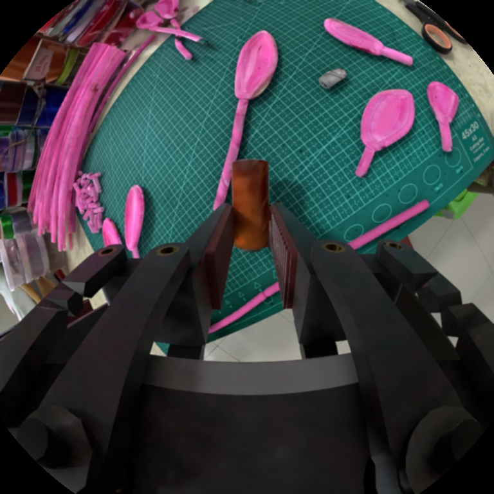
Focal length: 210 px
gripper approach distance the pink pipe cleaner @ (146, 44) ... 10 centimetres.
wrist-cam end effector alignment to the pink pipe cleaner @ (146, 44) ... Left: 12 centimetres, up: 20 centimetres.
